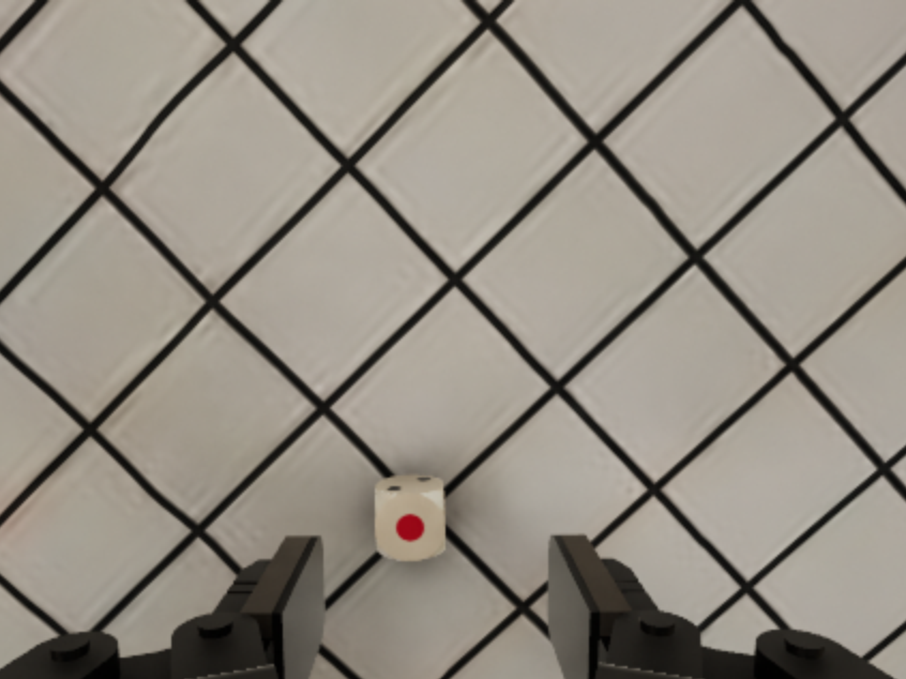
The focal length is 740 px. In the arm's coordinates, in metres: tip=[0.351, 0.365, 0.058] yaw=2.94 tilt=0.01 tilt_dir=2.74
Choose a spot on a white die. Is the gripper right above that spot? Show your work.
White die: pixel (416, 500)
Where the gripper would land: (434, 534)
Offset right in the image ≈ -0.005 m
Offset up in the image ≈ 0.008 m
Image right, in the arm's axes = (cos(yaw), sin(yaw)) = (cos(2.94), sin(2.94)) = (-0.980, 0.200)
Image up, in the arm's axes = (-sin(yaw), cos(yaw)) = (-0.200, -0.980)
Move = offset right × image right + offset up × image up = -0.005 × (-0.980, 0.200) + 0.008 × (-0.200, -0.980) = (0.003, -0.009) m
New position = tip + move = (0.351, 0.365) + (0.003, -0.009) = (0.354, 0.356) m
Length of the move = √(0.003² + (-0.009)²) = 0.009 m
Lined up (within 0.02 m)? 0.009 < 0.02, so yes
